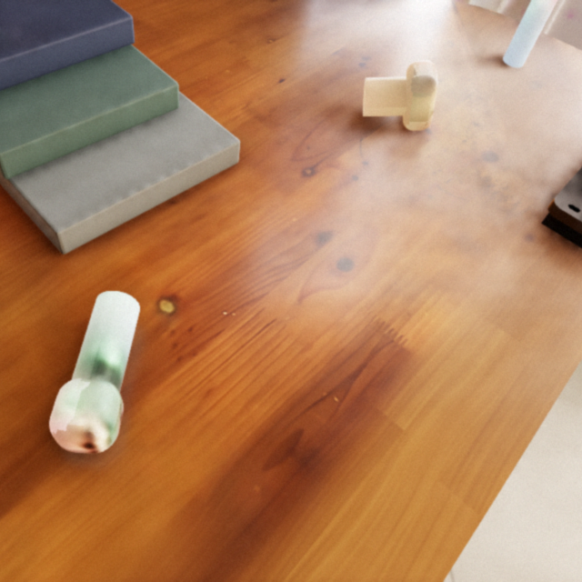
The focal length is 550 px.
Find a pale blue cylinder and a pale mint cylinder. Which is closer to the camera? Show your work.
Pale blue cylinder: at (534, 23), depth ≈ 58.7 cm
Pale mint cylinder: at (80, 431), depth ≈ 29.3 cm
Depths: 29.3 < 58.7
Answer: pale mint cylinder
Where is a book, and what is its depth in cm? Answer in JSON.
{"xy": [143, 161], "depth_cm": 43.3}
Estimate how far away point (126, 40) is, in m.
0.474
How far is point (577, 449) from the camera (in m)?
1.170
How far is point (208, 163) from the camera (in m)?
0.450
